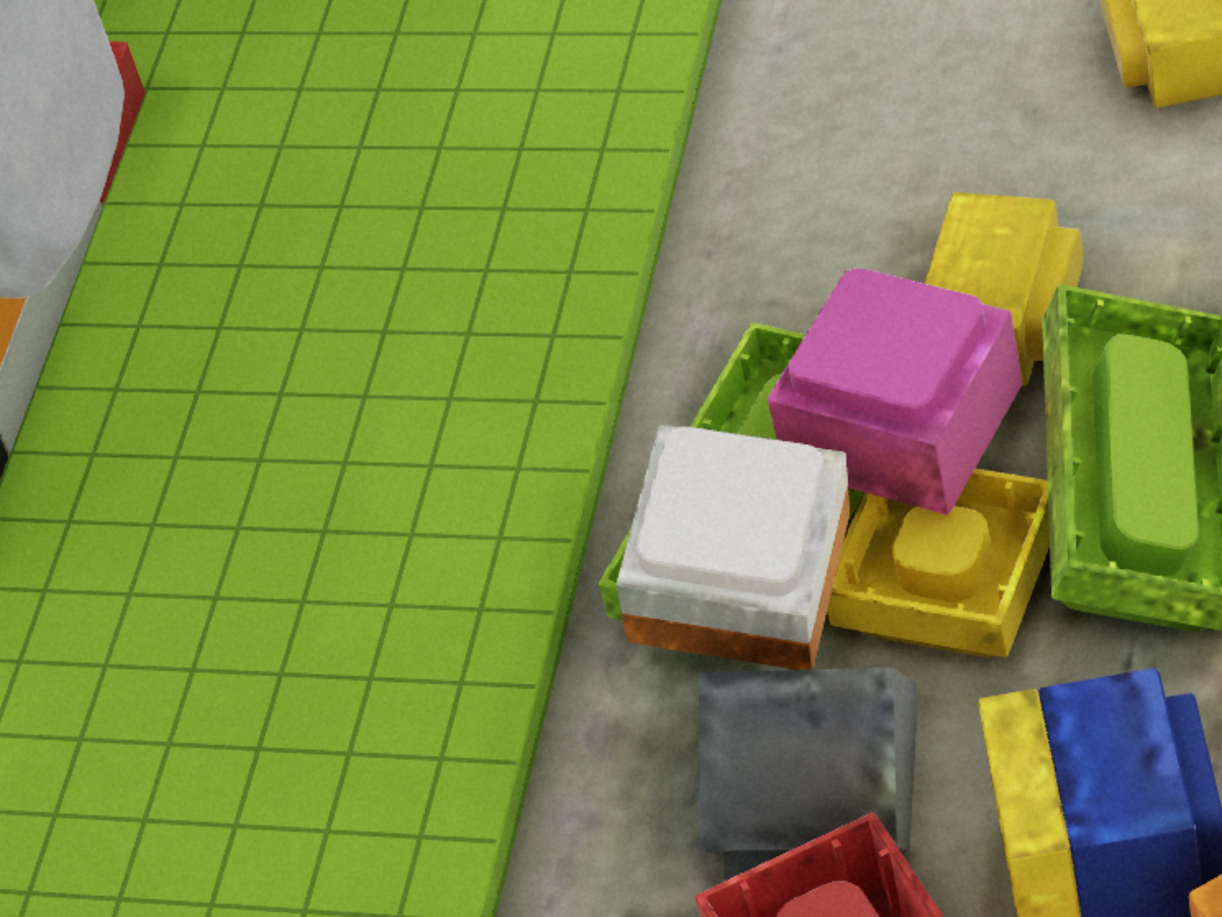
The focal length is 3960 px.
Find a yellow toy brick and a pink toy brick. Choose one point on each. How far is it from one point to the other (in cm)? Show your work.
Yellow toy brick: at (1208, 41), depth ≈ 73.7 cm
Pink toy brick: at (919, 410), depth ≈ 66.1 cm
Gap in the image plane ≈ 9.2 cm
Depth gap = 73.7 − 66.1 = 7.6 cm
Total distance = √(gap in the image plane² + depth gap²) = √(9.2² + 7.6²) = 11.9 cm
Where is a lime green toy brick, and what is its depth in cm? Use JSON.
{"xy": [1163, 373], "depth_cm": 68.3}
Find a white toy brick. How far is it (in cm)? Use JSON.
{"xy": [720, 527], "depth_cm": 64.2}
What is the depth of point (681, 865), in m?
0.653
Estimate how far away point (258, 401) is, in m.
0.730
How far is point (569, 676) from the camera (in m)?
0.684
